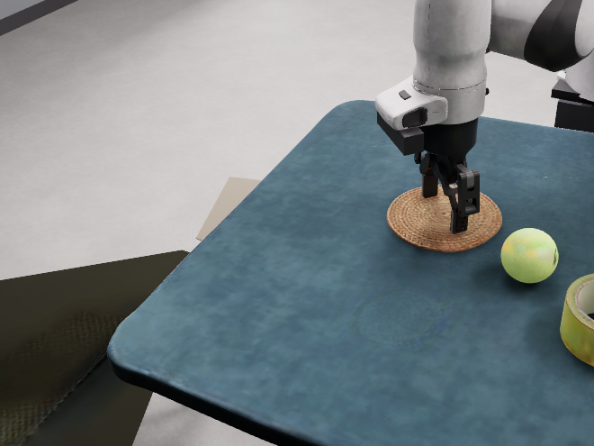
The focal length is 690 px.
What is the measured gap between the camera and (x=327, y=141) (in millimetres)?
1145

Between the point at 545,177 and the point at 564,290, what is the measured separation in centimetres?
24.6

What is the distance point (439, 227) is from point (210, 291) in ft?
1.037

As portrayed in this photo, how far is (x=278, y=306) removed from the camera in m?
0.834

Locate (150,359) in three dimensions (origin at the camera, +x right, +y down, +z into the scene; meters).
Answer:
(-0.166, 0.154, 0.785)

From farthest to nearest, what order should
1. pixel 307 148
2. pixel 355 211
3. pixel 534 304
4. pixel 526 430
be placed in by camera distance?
pixel 307 148
pixel 355 211
pixel 534 304
pixel 526 430

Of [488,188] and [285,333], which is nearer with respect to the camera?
[285,333]

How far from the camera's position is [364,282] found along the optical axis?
0.854m

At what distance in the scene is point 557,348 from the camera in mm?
738

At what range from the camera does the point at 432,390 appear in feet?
2.327

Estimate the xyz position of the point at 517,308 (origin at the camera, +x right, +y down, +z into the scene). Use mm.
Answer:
(256, 99, 792)

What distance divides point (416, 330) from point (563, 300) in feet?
0.587

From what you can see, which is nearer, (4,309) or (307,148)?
(307,148)

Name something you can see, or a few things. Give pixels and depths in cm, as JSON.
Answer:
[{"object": "yellow green ball", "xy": [524, 258], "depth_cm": 78.6}]

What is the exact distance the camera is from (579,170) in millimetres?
1006

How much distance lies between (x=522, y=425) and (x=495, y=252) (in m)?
0.266

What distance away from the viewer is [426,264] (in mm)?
870

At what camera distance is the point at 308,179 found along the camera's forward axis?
105.6cm
